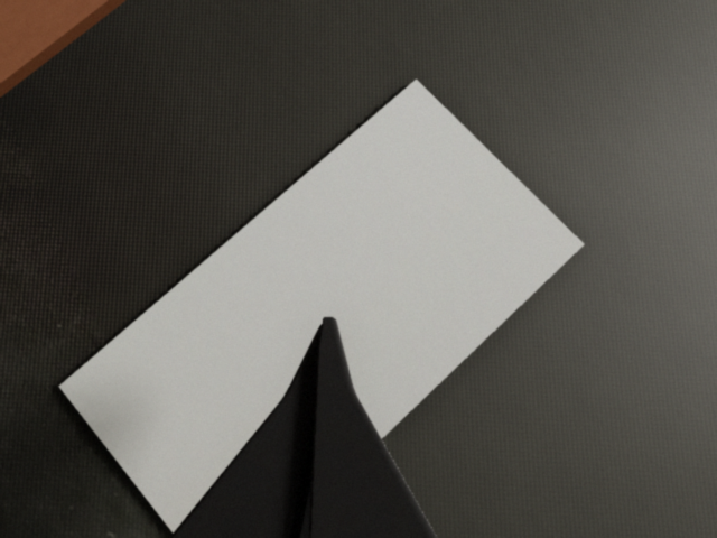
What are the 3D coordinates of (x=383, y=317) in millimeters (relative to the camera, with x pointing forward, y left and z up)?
(185, -10, -20)

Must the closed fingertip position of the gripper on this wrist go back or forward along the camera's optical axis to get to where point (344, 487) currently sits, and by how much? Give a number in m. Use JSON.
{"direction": "back", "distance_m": 0.060}

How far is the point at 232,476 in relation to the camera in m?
0.075

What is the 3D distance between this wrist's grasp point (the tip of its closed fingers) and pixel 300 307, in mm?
59

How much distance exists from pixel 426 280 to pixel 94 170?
0.501 ft

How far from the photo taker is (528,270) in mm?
188

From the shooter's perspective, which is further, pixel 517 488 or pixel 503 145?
pixel 503 145

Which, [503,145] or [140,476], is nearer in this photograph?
[140,476]

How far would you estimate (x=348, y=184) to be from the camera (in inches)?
7.65

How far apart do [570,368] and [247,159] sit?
0.163 metres

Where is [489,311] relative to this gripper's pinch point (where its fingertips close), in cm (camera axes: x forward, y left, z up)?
(5.6, -6.2, 0.2)

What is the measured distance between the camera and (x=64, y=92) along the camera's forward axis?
20.6 cm

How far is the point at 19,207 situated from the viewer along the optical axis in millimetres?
198

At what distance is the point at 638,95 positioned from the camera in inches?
8.01

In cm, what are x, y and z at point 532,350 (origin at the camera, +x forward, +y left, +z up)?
(18.6, -7.2, -3.3)

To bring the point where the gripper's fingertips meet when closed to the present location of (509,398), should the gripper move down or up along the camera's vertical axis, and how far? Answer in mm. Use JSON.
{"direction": "down", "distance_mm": 34}

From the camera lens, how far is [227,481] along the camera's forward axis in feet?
0.243

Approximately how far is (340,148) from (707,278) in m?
0.164

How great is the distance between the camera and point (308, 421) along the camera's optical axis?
8.7 centimetres

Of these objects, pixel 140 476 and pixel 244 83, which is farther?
pixel 244 83

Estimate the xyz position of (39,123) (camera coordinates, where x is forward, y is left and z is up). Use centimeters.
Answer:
(20.4, 14.3, 6.5)

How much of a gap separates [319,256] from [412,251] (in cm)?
3.9

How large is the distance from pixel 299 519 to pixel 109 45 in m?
0.225

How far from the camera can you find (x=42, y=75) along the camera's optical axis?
8.17 inches

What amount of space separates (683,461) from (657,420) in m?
0.018
